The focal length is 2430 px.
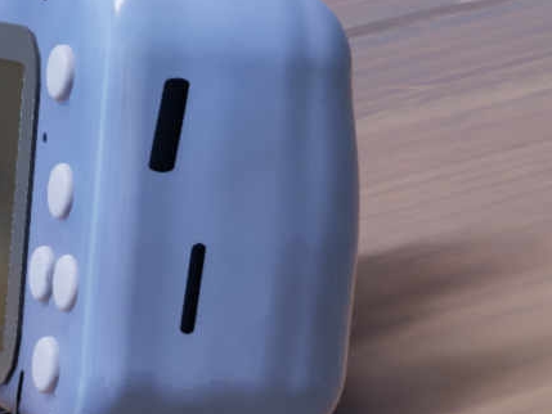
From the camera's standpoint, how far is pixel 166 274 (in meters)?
0.239

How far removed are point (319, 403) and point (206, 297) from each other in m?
0.018

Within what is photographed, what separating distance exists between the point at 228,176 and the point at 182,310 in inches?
0.55

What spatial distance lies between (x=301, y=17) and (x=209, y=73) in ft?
0.040

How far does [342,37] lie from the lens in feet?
0.809

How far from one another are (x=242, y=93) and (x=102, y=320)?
26 millimetres

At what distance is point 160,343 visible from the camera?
0.239 meters

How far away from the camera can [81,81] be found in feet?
0.792

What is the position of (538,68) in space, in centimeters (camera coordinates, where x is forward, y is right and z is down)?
(42.2, 4.6, -2.4)

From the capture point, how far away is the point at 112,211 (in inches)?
9.32

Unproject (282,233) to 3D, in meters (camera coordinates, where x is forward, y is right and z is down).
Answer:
(0.242, 0.001, 0.003)

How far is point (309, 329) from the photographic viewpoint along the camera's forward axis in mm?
246

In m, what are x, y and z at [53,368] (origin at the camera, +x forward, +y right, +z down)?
(0.244, -0.022, 0.016)

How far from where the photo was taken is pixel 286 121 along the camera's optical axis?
24.2 cm

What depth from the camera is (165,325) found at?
0.239 metres

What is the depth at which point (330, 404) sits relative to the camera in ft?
0.821

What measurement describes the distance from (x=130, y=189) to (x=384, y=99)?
18.8 centimetres
